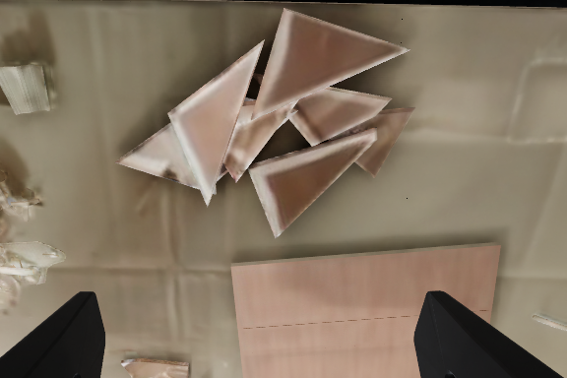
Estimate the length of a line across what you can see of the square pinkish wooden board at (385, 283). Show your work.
Real span ≈ 12.0 cm
Edge pixels: (234, 295), (496, 275)
Span in pixels = √((496 − 234)² + (295 − 275)²) = 263 px
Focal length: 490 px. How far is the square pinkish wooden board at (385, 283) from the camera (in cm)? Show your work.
Distance = focal length × real span ÷ span in pixels = 490 × 12.0 ÷ 263 = 22.4 cm
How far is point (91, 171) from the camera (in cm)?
20.6
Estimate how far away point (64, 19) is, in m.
0.18
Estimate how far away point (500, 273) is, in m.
0.23
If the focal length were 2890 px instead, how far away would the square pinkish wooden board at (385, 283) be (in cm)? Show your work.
Distance = focal length × real span ÷ span in pixels = 2890 × 12.0 ÷ 263 = 131.9 cm
